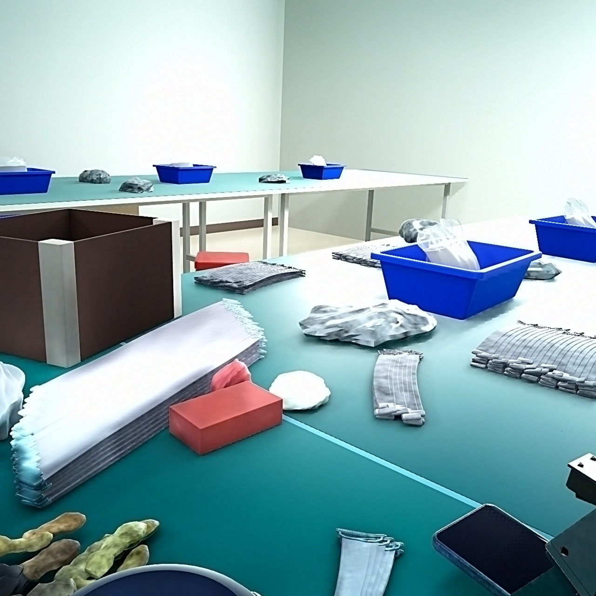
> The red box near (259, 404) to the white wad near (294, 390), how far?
As the crow flies, the red box near (259, 404) to the white wad near (294, 390) is 3.1 in.
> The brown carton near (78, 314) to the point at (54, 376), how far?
As the crow flies, the brown carton near (78, 314) to the point at (54, 376) is 3.9 in.
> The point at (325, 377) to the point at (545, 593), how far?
As the crow flies, the point at (325, 377) to the point at (545, 593) is 21.0 in.
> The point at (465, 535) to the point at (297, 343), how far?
As the crow flies, the point at (465, 535) to the point at (297, 343) is 23.1 in.
